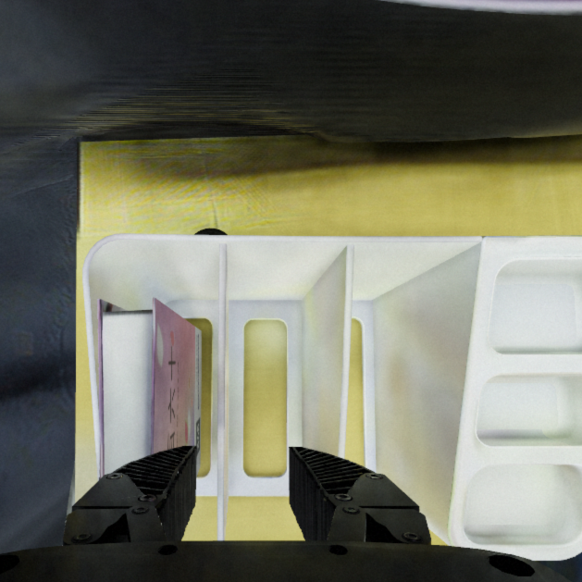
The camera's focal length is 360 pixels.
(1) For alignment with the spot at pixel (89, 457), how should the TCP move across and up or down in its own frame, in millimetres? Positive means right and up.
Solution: -169, -58
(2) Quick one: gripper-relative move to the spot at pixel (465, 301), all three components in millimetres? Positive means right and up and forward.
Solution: 153, 93, 69
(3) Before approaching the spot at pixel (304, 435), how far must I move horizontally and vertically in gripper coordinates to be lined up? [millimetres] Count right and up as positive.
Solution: 69, -28
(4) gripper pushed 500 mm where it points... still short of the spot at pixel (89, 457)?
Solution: No.
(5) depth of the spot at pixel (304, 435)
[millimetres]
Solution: 385
